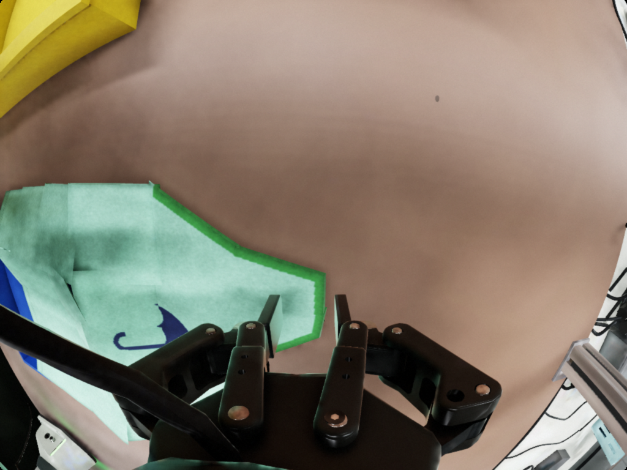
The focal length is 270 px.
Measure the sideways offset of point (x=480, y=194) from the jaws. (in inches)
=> 5.0 in to the right
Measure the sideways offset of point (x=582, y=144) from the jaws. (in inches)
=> 9.9 in to the right
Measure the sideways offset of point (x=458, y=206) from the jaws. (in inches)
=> 4.2 in to the right
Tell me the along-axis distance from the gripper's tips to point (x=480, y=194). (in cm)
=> 2.8 cm
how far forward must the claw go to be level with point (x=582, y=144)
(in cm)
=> 2.2 cm
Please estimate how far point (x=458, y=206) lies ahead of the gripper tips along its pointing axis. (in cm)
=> 2.9 cm
